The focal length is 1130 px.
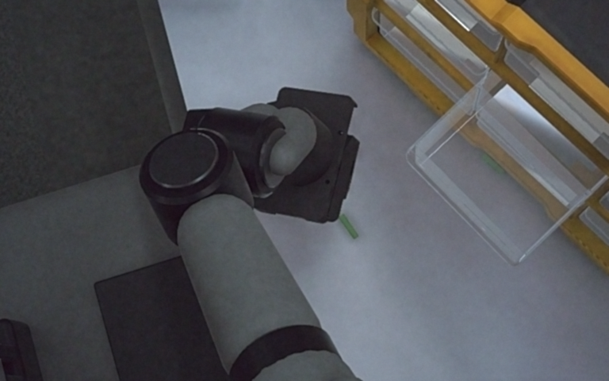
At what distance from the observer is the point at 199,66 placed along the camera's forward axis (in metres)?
1.05

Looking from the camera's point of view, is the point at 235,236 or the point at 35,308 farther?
the point at 35,308

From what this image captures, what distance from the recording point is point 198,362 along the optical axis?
1394 millimetres

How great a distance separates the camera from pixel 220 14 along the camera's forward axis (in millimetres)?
1059

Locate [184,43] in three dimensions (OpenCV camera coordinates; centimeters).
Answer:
(-11.2, -13.8, 105.6)

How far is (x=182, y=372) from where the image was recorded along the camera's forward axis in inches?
54.84

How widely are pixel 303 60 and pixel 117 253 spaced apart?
1.616 ft

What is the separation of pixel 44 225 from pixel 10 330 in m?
0.16

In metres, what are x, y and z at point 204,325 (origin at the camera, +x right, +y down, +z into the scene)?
(-0.124, 0.167, 1.402)

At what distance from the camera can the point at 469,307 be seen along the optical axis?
999 mm

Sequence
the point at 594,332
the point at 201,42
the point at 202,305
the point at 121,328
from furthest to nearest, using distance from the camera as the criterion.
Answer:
1. the point at 121,328
2. the point at 201,42
3. the point at 594,332
4. the point at 202,305

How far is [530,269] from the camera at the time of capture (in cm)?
100.3

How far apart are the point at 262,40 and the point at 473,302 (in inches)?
12.13

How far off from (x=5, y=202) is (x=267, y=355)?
111.4cm

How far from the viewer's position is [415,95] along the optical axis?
1037mm

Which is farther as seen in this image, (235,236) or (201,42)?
(201,42)

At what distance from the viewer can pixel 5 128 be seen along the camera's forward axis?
1.67 metres

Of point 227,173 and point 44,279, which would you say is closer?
point 227,173

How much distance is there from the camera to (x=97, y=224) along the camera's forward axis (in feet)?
4.72

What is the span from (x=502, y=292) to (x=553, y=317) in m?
0.05

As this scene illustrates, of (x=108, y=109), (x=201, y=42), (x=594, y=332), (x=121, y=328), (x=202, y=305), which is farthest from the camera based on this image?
(x=108, y=109)

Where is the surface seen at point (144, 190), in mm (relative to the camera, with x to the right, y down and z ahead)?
(-102, 0, 723)

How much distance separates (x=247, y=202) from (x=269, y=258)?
85 millimetres
